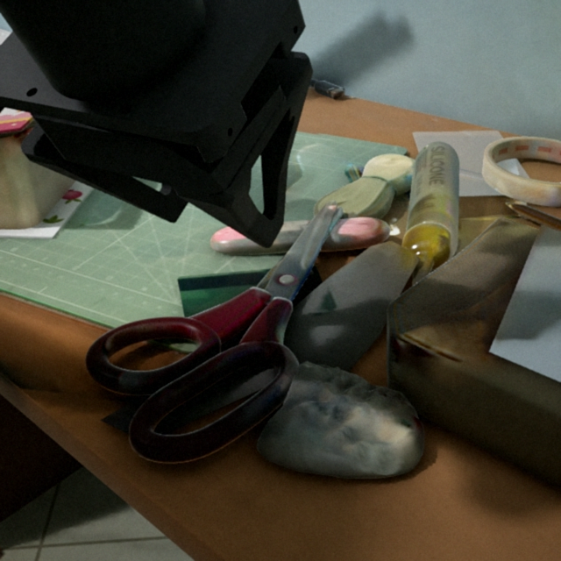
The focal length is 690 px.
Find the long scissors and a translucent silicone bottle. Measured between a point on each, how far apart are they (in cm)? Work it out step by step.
Long scissors: at (209, 363), depth: about 31.2 cm
Translucent silicone bottle: at (441, 173), depth: about 44.5 cm
Offset in the image plane: about 17.2 cm
Depth offset = 44.5 - 31.2 = 13.3 cm
Straight-line distance = sqrt(offset in the image plane^2 + depth offset^2) = sqrt(17.2^2 + 13.3^2) = 21.7 cm
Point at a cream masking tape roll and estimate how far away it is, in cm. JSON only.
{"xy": [551, 197], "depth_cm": 46.6}
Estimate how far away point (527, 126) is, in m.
0.58
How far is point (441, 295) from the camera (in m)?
0.31
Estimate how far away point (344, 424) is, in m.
0.28
